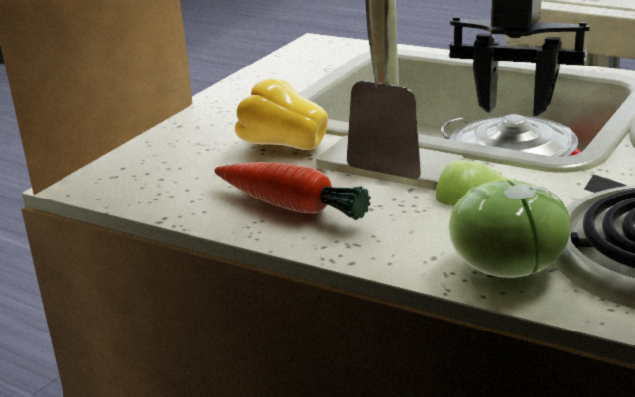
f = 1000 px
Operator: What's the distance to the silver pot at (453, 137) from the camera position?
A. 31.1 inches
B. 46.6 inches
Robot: A
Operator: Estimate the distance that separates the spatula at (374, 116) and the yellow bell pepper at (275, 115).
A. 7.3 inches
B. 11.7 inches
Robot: A
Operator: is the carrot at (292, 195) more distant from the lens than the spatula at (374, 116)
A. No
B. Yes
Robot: B
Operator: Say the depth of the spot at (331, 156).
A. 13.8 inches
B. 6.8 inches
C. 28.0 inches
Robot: C
